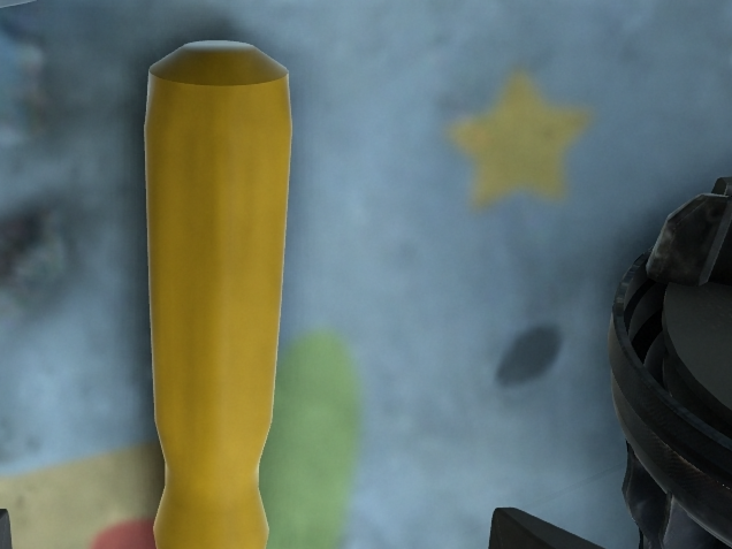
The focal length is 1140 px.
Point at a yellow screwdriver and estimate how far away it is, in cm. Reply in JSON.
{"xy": [211, 127], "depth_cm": 14.9}
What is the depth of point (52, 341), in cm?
18.4
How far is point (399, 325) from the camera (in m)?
0.184
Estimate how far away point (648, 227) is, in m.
0.178
